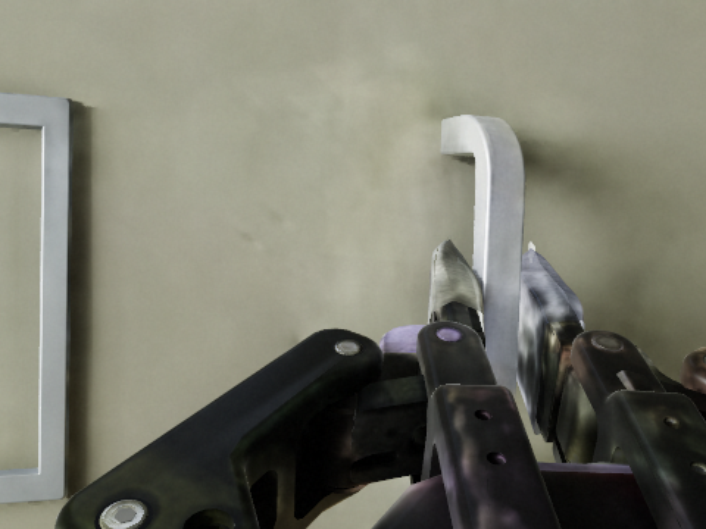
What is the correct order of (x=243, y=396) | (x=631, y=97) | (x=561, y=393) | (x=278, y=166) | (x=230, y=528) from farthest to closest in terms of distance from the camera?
(x=631, y=97) → (x=278, y=166) → (x=561, y=393) → (x=243, y=396) → (x=230, y=528)

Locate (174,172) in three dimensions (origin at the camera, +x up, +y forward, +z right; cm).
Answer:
(2.1, 16.7, -4.1)

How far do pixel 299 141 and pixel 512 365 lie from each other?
72mm

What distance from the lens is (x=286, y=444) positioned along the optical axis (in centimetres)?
10.6

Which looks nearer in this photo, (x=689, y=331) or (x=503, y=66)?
(x=503, y=66)

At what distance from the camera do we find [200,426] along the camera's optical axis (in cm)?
10.0

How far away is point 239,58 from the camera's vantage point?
169 mm

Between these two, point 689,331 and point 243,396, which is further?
point 689,331

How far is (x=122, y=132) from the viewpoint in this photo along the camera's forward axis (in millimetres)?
164

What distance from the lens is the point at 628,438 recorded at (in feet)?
0.32

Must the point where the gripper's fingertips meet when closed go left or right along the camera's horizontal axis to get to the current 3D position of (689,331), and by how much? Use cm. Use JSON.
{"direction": "right", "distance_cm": 6.6}

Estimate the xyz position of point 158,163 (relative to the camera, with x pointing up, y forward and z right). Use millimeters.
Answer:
(23, 166, -44)

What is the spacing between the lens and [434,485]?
0.10m

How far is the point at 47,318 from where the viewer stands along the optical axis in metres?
0.16

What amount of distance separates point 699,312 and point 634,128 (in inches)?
2.28

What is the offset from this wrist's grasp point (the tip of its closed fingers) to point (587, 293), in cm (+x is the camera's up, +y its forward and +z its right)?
(0.0, 2.3, 3.3)

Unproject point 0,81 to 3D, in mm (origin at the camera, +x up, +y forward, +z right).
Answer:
(39, 157, -74)

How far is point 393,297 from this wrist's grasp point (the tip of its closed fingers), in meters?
0.02

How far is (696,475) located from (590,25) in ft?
0.45

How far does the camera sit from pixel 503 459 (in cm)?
9.0

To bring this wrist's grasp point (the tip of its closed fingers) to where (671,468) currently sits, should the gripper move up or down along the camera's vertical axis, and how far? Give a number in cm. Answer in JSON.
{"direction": "down", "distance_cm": 1.8}

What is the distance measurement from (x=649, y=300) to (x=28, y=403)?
0.532 feet

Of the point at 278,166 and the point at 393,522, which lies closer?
the point at 393,522

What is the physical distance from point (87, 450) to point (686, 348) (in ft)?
0.54

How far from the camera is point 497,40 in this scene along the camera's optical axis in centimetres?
18.4

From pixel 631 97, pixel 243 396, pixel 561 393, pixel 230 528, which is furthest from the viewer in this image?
pixel 631 97

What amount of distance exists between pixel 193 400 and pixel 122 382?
0.02 metres
